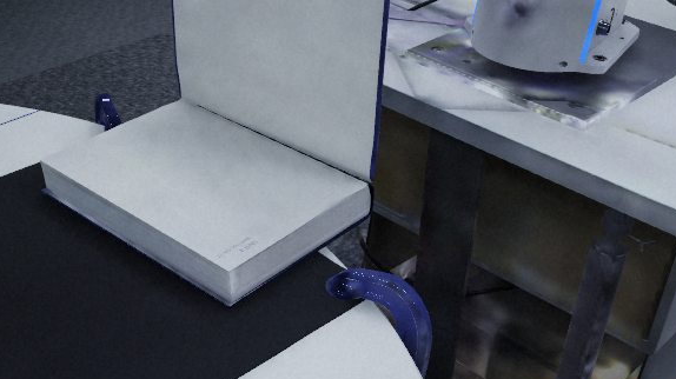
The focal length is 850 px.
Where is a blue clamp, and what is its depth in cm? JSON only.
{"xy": [388, 287], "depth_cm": 68.0}
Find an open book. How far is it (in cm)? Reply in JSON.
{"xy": [258, 85], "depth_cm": 81.1}
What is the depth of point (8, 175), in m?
0.840
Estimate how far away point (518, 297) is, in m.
1.393
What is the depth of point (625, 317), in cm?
106.1
